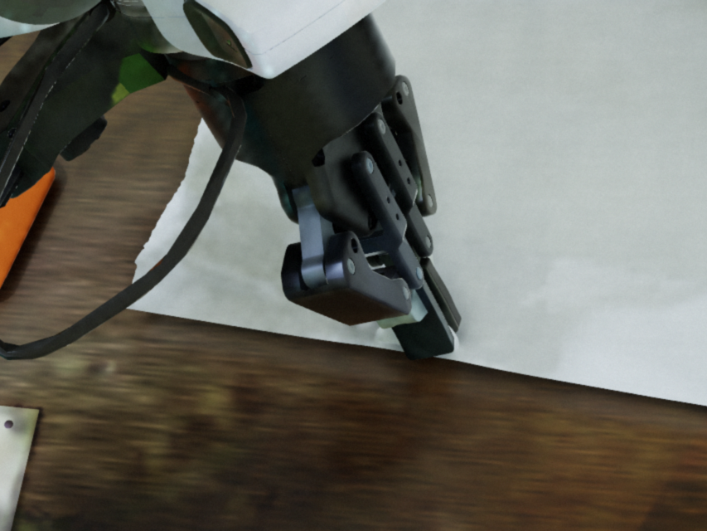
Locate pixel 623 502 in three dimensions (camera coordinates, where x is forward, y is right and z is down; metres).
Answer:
(0.707, 0.111, 0.097)

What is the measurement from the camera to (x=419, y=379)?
73.8cm

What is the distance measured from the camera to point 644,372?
0.72 m

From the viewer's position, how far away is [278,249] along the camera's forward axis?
763 millimetres

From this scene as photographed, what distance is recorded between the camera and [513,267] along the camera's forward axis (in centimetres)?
75.4

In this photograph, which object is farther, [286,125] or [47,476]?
[47,476]

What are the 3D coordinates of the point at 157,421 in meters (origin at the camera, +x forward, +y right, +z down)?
(0.736, -0.084, 0.067)

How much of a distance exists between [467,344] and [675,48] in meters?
0.19

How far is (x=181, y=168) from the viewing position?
0.80m

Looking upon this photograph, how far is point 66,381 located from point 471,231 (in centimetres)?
19.0

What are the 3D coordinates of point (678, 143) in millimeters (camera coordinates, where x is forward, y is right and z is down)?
(782, 148, -56)

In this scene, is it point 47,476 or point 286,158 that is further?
point 47,476

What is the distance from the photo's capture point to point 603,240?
0.76m

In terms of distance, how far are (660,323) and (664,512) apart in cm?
8.3

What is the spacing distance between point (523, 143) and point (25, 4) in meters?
0.34

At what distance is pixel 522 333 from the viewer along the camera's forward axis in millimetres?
732

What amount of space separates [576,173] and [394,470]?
162mm

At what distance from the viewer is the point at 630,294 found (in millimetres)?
745

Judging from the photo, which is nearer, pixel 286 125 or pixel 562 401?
pixel 286 125

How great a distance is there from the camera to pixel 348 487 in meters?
0.72

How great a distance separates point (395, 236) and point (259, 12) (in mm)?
150
